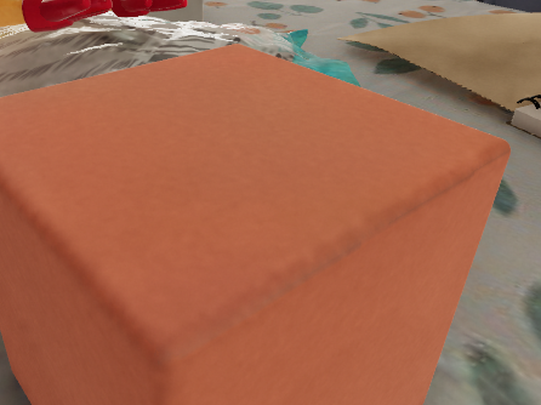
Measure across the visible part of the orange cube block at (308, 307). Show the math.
Real size ≈ 9.0 cm
Opposite edges: (22, 388), (473, 261)
Size in the image = √((473 - 22)² + (388 - 261)²) = 469 px
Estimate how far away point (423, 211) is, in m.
0.073
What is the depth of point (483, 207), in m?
0.089
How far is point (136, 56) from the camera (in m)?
0.209
